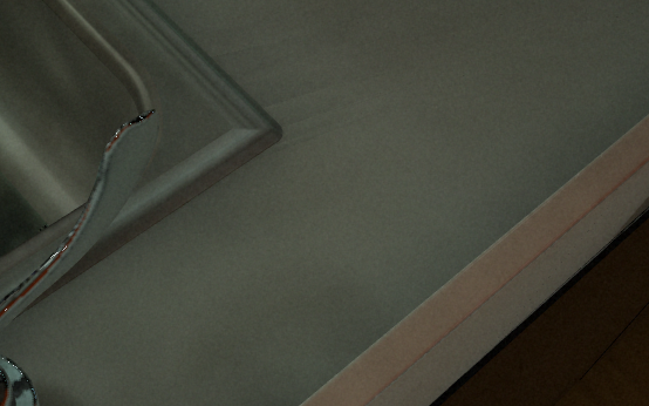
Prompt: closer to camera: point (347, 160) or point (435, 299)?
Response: point (435, 299)

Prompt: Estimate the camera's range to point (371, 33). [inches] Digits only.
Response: 21.8

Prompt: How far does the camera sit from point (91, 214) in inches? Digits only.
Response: 15.2

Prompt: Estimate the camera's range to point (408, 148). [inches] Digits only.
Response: 20.5

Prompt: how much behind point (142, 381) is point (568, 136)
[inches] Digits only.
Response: 3.9

